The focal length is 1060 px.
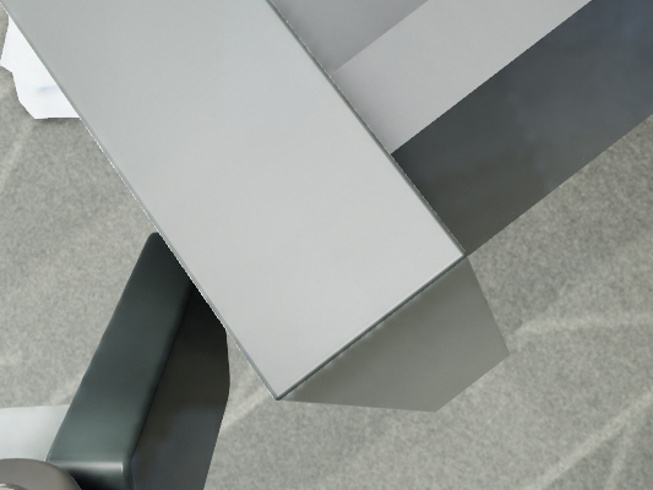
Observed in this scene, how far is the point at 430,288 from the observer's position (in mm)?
92

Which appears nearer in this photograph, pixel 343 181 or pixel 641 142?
pixel 343 181

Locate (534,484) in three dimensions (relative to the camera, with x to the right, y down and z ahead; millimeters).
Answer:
(170, 195, 865)

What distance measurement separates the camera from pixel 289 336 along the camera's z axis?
0.09m

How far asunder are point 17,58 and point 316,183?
958mm

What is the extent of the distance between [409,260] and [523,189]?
0.10m

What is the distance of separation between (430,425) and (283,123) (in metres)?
0.82

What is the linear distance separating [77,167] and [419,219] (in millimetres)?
930

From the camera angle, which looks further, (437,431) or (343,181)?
(437,431)

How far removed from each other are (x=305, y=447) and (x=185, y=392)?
0.82 meters

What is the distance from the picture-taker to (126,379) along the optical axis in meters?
0.09

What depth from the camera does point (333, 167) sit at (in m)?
0.09

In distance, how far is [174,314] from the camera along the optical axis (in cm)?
9.8

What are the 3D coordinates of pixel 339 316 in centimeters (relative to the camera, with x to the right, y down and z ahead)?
(0.1, 0.6, 9.1)

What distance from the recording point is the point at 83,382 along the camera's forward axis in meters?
0.09

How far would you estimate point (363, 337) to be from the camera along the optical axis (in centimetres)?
9.1

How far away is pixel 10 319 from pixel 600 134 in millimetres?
857

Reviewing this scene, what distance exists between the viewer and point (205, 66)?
0.10 m

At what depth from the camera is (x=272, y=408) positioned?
0.92m

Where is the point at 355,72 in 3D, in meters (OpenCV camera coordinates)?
(0.003, -0.020, 0.122)
